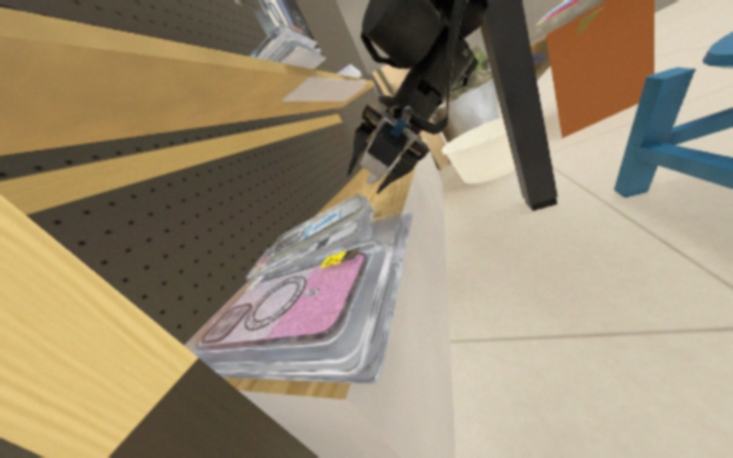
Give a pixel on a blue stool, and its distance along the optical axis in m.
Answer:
(647, 145), 0.344 m

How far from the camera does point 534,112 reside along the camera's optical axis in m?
0.406

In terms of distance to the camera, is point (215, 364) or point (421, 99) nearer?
point (215, 364)

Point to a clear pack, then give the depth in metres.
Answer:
(291, 244), 0.298 metres

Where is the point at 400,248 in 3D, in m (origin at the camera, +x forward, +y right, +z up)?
(0.230, 0.035, -0.020)

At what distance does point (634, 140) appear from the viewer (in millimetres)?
359

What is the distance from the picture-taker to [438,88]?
0.841ft

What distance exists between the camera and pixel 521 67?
380 mm

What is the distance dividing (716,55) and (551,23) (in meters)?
0.523

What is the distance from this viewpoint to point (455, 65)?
244 mm

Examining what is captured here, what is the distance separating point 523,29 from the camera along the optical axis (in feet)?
1.170

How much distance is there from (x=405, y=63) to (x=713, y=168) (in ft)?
1.259

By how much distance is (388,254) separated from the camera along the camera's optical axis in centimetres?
17.3

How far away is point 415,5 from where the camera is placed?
200 millimetres

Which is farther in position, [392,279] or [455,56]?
[455,56]

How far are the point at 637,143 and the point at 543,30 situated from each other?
1.656 ft

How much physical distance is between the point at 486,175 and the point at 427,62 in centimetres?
57.4

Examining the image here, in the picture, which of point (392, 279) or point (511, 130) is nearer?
point (392, 279)

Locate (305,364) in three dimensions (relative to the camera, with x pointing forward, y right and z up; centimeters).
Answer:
(11.9, -3.3, -7.4)
